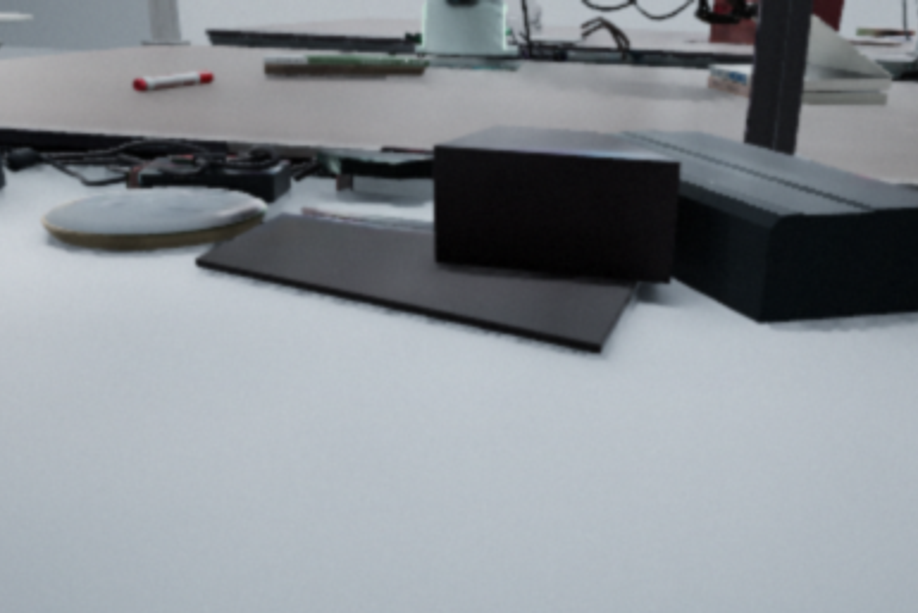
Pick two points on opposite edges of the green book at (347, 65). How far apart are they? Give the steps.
True size ≈ 23.8 cm
Edges: (265, 65), (428, 65)
Size in pixels = 428 - 265 = 163 px
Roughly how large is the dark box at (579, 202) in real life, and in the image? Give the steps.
True size ≈ 13.0 cm
Edges: (434, 189), (676, 212)
Size in pixels = √((676 - 434)² + (212 - 189)²) = 243 px
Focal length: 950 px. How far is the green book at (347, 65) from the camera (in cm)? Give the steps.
Depth = focal length · true size / size in pixels = 950 · 23.8 / 163 = 138.7 cm
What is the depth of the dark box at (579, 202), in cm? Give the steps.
Depth = focal length · true size / size in pixels = 950 · 13.0 / 243 = 50.8 cm
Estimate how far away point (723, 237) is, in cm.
48.6
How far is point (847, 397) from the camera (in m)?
0.386
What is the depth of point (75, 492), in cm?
30.0
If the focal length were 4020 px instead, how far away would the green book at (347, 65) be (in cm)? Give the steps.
Depth = focal length · true size / size in pixels = 4020 · 23.8 / 163 = 587.0 cm
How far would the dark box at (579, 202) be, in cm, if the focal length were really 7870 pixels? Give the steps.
Depth = focal length · true size / size in pixels = 7870 · 13.0 / 243 = 421.0 cm
